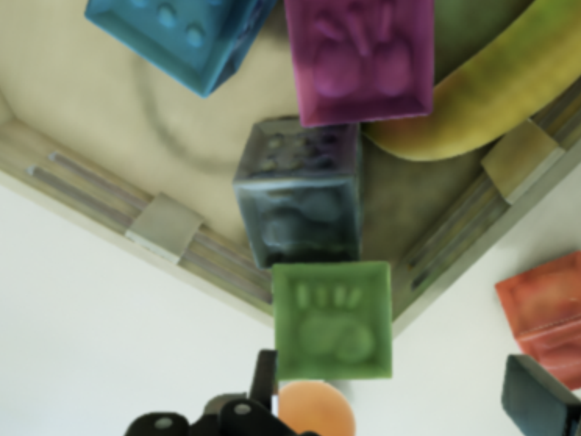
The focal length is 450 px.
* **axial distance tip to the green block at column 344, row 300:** 39 millimeters
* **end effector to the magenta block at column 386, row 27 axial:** 30 millimeters
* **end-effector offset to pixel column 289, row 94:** left: 38 millimeters / up: 109 millimeters / forward: 95 millimeters
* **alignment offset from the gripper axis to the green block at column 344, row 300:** left: 13 millimeters / up: 13 millimeters
